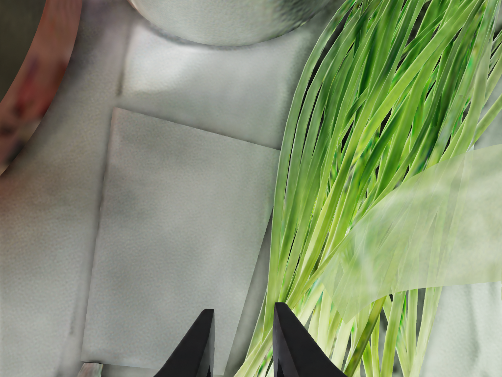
(1) Along the line the hand is pointing, how far ahead of the fingertips does the clear plastic bag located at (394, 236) lie in centimeters? Reply in plain English.
Solution: 3.7 centimeters in the pointing direction.
(2) Which way should you move, and how far in each direction, so you point directly at the clear plastic bag in centimeters? Reply in plain English.
Solution: Correction is 5.7 centimeters right and 0.6 centimeters up.
(3) Find the left/right offset of the green onion located at (300, 284) relative to the tips of the gripper. I need it in centimeters. Reply in plain English.
Solution: Approximately 2.8 centimeters right.
(4) Does the end effector have to travel left to line up with the surface at (440, 31)? (Y/N)
Solution: N
(5) Across and up/down, how far is the surface at (217, 355) from where the TCP is pointing in centimeters? Reply in plain English.
Solution: I'd say 1.7 centimeters left and 11.0 centimeters down.
(6) How far is the surface at (321, 174) from where the fingertips are in centimeters? Reply in plain English.
Solution: The fingertips are 13.2 centimeters from the surface at (321, 174).
